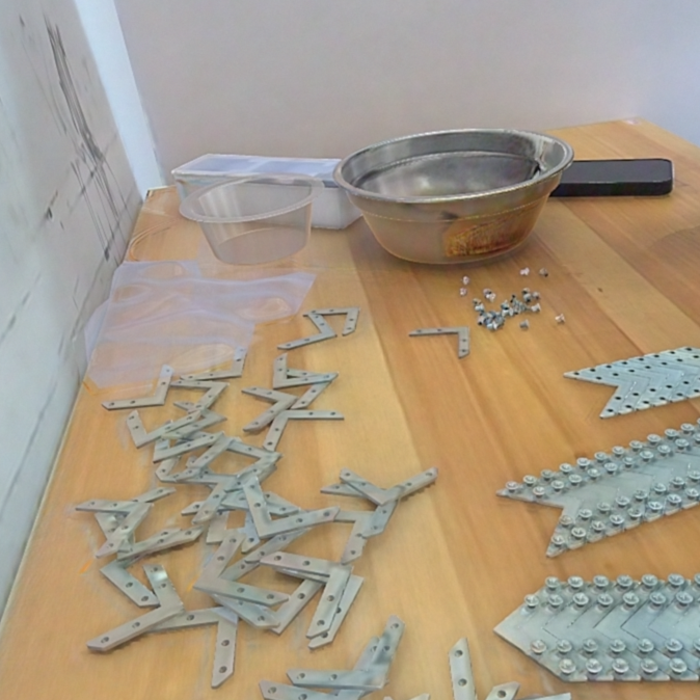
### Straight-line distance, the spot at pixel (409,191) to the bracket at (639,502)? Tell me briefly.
Around 0.45 m, point to point.

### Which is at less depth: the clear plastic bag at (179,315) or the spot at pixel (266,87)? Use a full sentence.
The clear plastic bag at (179,315) is closer to the camera.

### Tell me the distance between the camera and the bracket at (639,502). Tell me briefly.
0.37 m or so.

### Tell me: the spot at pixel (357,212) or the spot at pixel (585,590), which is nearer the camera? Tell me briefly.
The spot at pixel (585,590) is closer to the camera.

